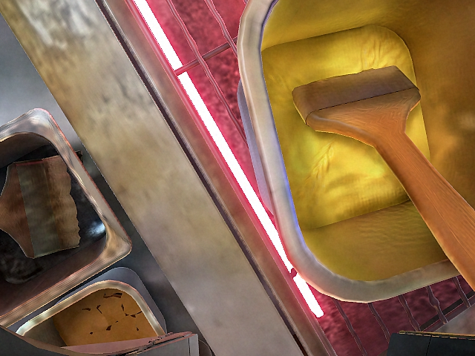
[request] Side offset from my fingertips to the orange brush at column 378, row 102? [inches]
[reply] 2.4 inches right
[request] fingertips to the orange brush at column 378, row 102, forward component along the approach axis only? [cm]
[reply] 13.3 centimetres
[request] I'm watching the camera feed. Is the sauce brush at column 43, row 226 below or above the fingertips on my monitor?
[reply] above
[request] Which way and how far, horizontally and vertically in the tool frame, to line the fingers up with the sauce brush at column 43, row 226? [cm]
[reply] 21.8 centimetres left, 13.1 centimetres down
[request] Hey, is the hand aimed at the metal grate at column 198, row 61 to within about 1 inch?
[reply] no
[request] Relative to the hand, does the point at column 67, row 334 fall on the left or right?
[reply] left
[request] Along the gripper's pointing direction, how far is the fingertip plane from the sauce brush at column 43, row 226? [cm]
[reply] 28.7 centimetres
